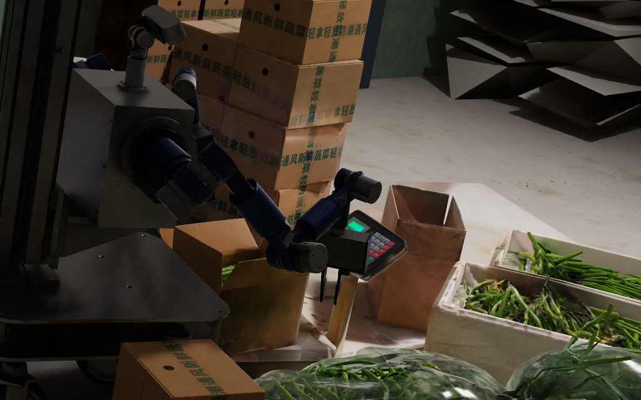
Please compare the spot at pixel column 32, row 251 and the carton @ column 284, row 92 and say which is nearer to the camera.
the spot at pixel column 32, row 251
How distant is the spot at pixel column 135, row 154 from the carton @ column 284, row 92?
3.6 ft
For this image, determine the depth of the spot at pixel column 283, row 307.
12.6 ft
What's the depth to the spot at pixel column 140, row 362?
9.6 ft
